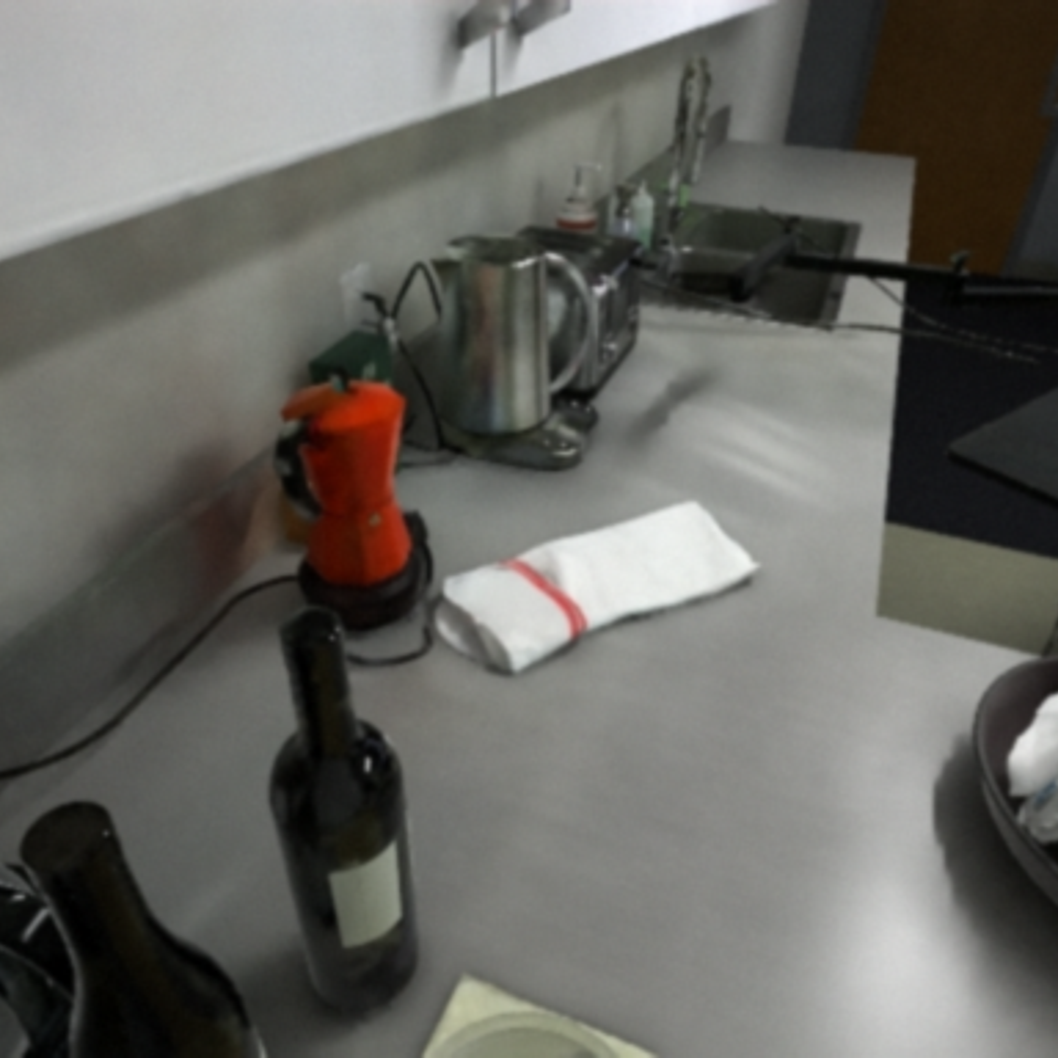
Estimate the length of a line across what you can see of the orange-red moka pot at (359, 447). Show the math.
True size ≈ 21.1 cm
Edge pixels: (336, 366), (344, 583)
Size in pixels = √((344 − 336)² + (583 − 366)²) = 217 px
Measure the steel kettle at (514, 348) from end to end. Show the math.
True size ≈ 24.8 cm
Edge pixels: (508, 234), (519, 432)
Size in pixels = √((519 − 508)² + (432 − 234)²) = 198 px
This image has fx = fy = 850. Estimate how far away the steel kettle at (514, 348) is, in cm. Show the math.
Depth = focal length × true size ÷ size in pixels = 850 × 24.8 ÷ 198 = 106.5 cm
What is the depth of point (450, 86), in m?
0.443
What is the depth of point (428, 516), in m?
1.012
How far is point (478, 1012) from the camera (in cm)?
54.2
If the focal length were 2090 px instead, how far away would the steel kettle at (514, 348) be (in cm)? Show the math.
Depth = focal length × true size ÷ size in pixels = 2090 × 24.8 ÷ 198 = 261.8 cm
